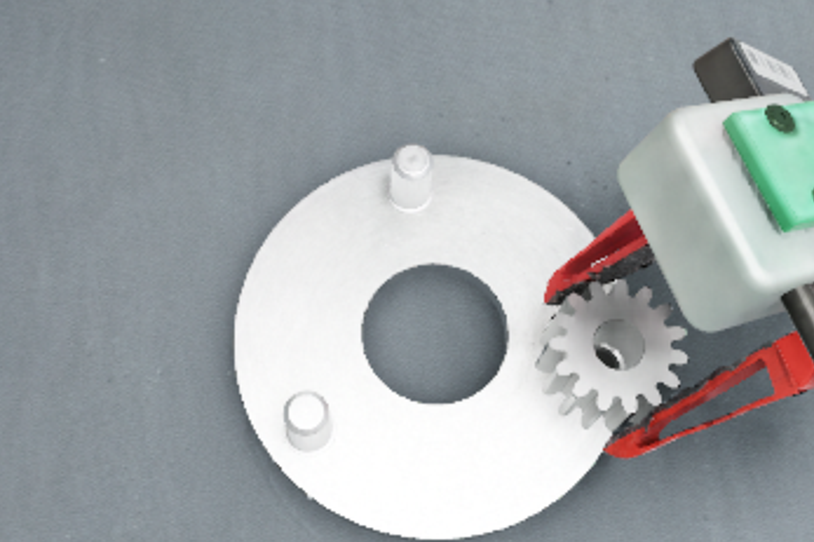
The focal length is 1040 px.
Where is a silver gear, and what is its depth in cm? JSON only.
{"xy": [604, 393], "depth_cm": 30.1}
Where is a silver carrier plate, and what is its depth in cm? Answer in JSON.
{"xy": [329, 456], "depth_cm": 33.8}
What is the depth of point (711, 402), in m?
0.361
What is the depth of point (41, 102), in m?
0.392
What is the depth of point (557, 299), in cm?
32.1
